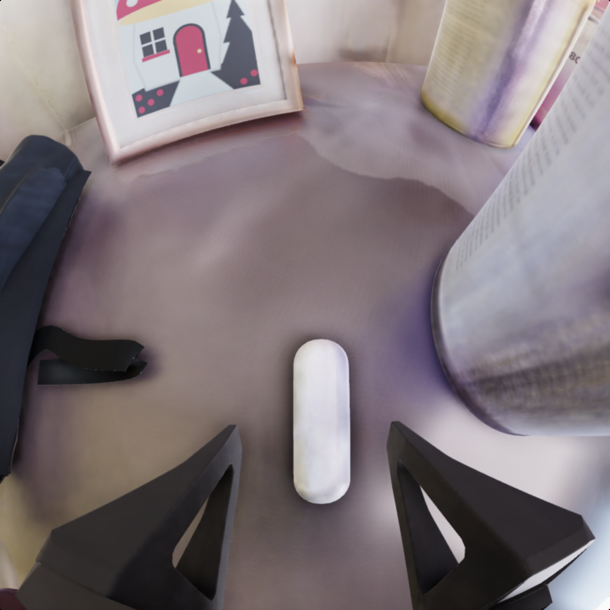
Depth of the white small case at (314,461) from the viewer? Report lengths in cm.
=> ~10.3 cm.
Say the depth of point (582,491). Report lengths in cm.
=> ~9.9 cm.
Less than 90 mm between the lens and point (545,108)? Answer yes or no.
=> No.
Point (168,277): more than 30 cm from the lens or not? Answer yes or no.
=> No.
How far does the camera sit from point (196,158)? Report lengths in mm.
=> ~178 mm.
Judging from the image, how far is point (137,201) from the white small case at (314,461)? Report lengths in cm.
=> ~18.5 cm.
